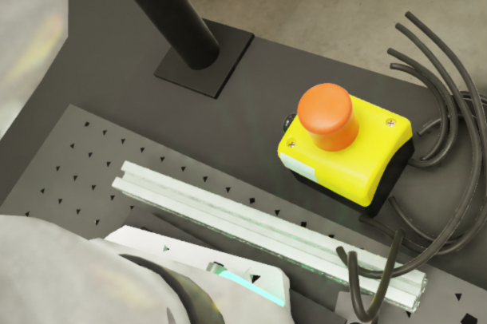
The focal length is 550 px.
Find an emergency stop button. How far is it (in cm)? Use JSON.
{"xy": [333, 132], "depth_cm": 36.7}
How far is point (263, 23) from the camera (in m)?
1.794
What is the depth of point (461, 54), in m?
1.538
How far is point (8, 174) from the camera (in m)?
0.565
